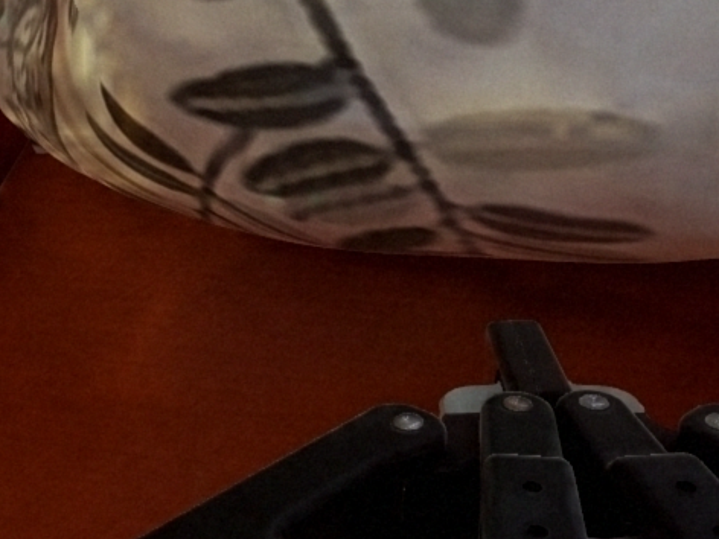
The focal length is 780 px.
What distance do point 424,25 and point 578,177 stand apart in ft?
0.164

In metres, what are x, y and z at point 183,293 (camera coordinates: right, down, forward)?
(-0.068, 0.009, 0.302)

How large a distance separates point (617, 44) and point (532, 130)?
25 millimetres

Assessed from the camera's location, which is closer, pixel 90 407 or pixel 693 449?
pixel 693 449

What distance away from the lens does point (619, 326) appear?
0.861ft

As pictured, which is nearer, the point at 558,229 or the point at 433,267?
the point at 558,229

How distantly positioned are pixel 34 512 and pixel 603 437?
20.7 cm

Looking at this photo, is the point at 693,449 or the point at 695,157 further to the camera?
the point at 695,157

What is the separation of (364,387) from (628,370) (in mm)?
87

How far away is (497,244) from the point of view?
20.9 cm

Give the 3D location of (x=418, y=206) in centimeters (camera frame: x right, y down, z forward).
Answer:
(1.5, -1.6, 19.4)

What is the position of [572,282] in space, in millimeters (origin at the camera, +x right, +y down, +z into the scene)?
(76, 5, 277)

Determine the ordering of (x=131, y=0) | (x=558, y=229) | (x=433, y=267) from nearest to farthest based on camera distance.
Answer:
(x=131, y=0) < (x=558, y=229) < (x=433, y=267)

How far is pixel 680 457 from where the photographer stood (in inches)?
3.98

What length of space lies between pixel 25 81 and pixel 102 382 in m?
0.111

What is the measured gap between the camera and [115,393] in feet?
0.910

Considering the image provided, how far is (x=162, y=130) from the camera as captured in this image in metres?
0.194

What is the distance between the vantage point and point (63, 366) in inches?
11.40

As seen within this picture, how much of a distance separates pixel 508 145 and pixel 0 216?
0.267m

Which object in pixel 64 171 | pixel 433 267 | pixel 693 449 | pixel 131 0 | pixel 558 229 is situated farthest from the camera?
pixel 64 171

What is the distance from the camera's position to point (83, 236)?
333 millimetres

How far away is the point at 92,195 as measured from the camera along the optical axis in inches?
13.73

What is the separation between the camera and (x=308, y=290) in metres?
0.292
